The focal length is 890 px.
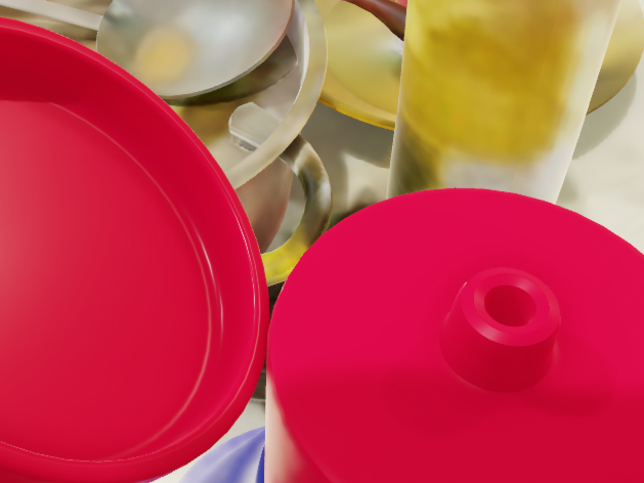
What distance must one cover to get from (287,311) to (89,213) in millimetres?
13

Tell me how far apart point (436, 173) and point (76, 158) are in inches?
12.74

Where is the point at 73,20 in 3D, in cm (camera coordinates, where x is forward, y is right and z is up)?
(41.7, -11.6, 10.2)

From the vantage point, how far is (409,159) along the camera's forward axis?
38.0cm

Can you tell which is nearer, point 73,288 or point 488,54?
point 73,288

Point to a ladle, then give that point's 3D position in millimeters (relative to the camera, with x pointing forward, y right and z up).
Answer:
(231,12), at (420, -42, 106)

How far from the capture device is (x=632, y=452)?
0.151 feet

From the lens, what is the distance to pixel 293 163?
36.7 centimetres

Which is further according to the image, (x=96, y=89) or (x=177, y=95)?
(x=177, y=95)

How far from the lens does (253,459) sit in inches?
3.34

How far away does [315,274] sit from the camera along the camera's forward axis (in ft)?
0.17

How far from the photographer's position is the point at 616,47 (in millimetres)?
517

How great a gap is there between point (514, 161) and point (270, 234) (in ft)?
0.41

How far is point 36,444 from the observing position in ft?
0.14

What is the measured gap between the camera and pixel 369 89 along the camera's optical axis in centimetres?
52.2

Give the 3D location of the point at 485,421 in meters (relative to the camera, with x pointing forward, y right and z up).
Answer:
(0.047, 0.009, -0.010)

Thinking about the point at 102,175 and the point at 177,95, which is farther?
the point at 177,95
